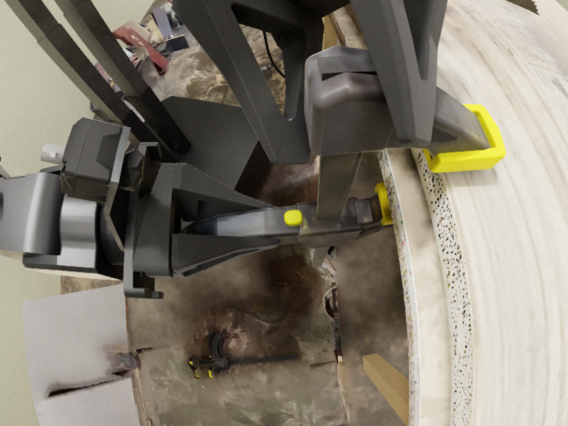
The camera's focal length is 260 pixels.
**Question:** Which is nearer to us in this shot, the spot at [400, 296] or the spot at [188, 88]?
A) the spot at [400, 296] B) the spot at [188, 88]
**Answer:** A

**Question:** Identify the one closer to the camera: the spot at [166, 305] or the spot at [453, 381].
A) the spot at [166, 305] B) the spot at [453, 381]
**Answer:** B

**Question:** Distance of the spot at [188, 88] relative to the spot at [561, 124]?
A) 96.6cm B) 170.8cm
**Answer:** B

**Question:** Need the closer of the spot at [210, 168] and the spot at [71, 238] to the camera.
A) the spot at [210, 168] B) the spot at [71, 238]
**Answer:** B

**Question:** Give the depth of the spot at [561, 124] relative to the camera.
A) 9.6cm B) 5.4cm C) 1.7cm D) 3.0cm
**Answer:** A

